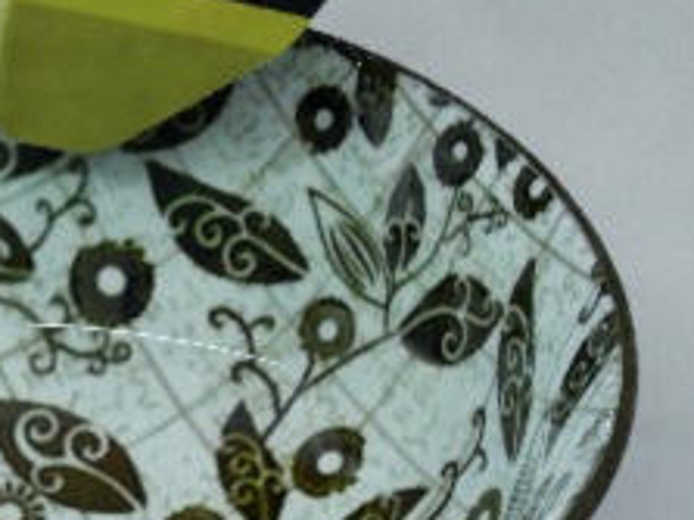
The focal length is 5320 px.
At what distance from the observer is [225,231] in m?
0.626

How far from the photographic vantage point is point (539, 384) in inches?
23.35

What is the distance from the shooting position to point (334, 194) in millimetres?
619

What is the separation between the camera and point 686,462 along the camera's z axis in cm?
65.6

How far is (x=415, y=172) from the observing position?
61.2 cm

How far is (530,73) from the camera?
0.714 m

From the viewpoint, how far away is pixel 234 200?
0.625 metres
